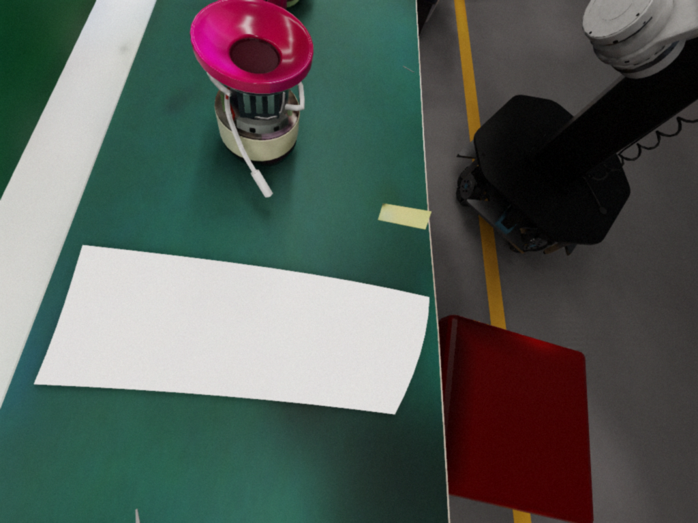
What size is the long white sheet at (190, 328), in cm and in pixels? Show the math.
Physical size ≈ 25.5 cm
Edges: (60, 314), (419, 354)
Apparent size = √((419 − 60)² + (354 − 314)²) = 361 px
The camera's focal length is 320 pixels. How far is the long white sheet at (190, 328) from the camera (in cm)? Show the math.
Distance = focal length × physical size ÷ apparent size = 320 × 25.5 ÷ 361 = 22.6 cm
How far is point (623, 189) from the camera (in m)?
1.10
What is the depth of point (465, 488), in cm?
49.9
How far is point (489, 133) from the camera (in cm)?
105.7
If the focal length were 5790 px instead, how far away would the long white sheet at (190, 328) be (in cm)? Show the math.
Distance = focal length × physical size ÷ apparent size = 5790 × 25.5 ÷ 361 = 409.0 cm
